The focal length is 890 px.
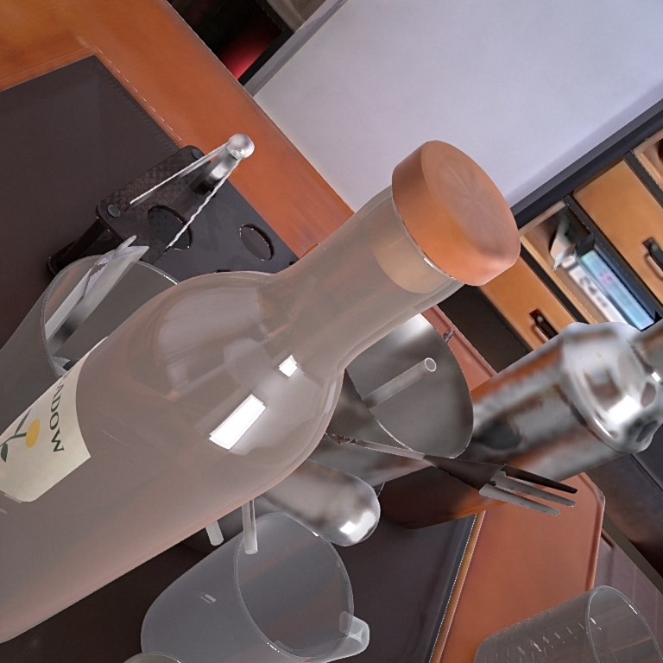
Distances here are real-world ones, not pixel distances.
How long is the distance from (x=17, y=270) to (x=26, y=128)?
112 mm

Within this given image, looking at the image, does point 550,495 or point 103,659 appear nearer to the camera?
point 550,495

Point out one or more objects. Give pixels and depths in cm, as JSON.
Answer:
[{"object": "cork topped clear bottle", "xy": [129, 438], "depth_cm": 26.9}, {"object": "steel drinking straw", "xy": [406, 381], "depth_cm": 36.8}, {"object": "steel muddler", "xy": [352, 508], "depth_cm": 30.6}, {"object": "bar fork", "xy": [468, 474], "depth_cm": 31.2}]

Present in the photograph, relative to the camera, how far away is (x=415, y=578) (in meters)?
0.611

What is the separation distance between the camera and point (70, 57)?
634 mm

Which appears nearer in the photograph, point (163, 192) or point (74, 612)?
point (74, 612)

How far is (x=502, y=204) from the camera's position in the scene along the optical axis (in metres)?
0.242

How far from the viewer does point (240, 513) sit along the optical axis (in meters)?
0.460

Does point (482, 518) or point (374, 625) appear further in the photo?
point (482, 518)

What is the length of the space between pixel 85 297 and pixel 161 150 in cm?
23.7

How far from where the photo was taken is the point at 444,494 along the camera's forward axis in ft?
1.906

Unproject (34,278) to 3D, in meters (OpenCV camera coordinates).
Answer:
(-0.174, -0.031, 0.523)

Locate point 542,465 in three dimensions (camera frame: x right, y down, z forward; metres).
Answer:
(0.127, 0.081, 0.537)

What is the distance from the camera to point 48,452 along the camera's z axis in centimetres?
29.4

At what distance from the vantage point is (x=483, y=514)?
697 millimetres

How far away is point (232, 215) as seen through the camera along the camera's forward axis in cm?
57.7

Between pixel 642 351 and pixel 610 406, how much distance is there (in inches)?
1.43

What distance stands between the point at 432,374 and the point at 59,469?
22.6 cm
